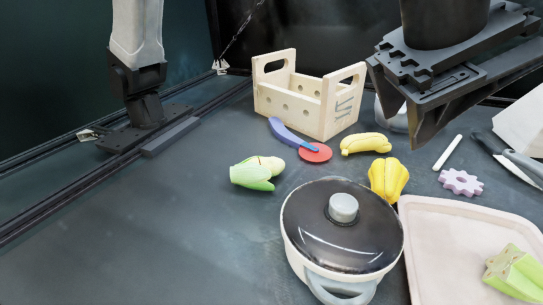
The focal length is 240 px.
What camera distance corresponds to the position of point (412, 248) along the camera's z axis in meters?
0.265

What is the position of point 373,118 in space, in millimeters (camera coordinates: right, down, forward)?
(230, -77, 534)

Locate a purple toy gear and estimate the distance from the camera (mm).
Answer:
(454, 179), 346 mm

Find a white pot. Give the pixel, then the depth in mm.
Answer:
(339,286), 189 mm

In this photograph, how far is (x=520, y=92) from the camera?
0.552 metres

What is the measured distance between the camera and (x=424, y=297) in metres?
0.223

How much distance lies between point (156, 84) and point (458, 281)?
51.0cm

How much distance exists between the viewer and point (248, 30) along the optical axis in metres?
0.750

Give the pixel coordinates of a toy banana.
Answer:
[357,142]

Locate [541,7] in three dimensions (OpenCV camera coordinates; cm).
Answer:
(53.8, -28.9, 47.0)

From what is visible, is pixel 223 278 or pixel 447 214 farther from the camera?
pixel 447 214

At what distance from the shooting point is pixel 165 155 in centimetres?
43.3

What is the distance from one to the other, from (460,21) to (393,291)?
0.783 ft

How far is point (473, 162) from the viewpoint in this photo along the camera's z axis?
393 mm

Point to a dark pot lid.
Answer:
[327, 235]

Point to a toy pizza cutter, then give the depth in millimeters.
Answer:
(310, 153), 412 millimeters

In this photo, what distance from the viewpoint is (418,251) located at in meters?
0.262

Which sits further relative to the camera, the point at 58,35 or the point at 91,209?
the point at 58,35

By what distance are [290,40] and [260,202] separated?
56.2 centimetres

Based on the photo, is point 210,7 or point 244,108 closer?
point 244,108

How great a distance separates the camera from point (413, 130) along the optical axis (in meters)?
0.219

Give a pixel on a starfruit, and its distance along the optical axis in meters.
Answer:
(513, 265), 0.212 meters

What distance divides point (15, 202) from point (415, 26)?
54.2 centimetres
